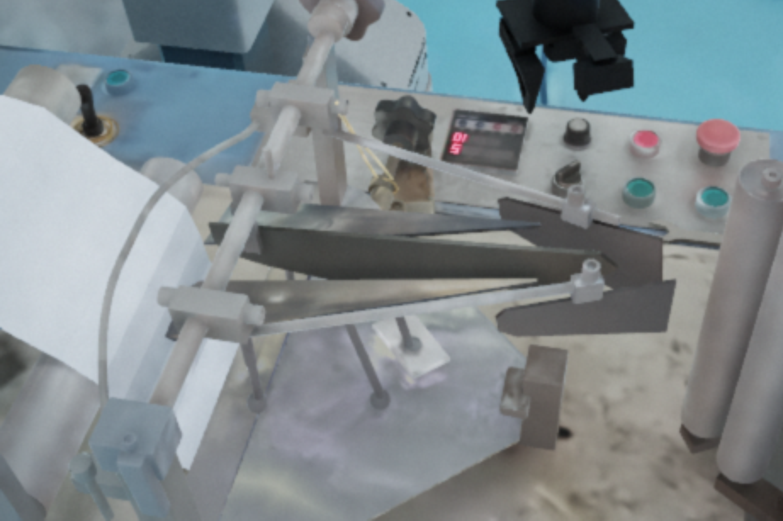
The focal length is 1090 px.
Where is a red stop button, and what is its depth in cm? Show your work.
Location: (714, 136)
Opposite edges: (696, 135), (740, 135)
Span in the image = 740 - 696 = 44 px
Actual span: about 3.9 cm
Depth = focal length * actual span / span in the image = 1090 * 3.9 / 44 = 96.6 cm
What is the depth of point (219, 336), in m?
0.60
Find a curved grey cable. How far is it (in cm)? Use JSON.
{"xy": [221, 148], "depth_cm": 78.7}
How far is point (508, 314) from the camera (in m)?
0.63
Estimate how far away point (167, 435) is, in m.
0.54
